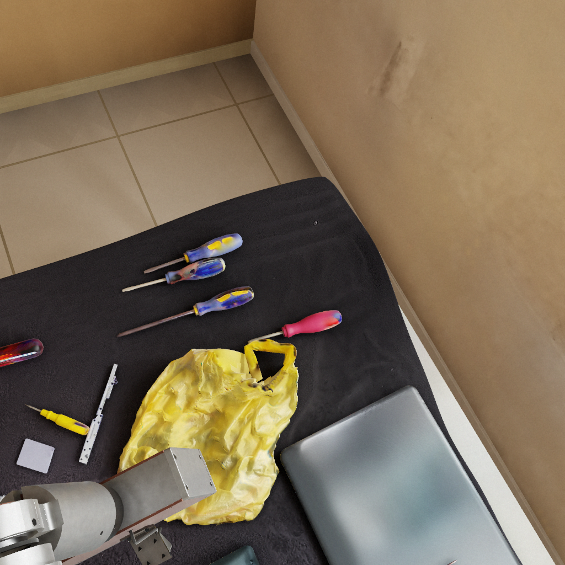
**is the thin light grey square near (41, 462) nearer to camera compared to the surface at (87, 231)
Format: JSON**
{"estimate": true}

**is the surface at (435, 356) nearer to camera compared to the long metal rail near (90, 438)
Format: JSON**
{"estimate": false}

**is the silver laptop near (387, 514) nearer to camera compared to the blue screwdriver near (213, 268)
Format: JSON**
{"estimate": true}

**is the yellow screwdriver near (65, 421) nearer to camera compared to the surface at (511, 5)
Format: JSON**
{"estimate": true}

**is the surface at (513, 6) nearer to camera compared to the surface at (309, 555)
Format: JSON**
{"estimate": false}

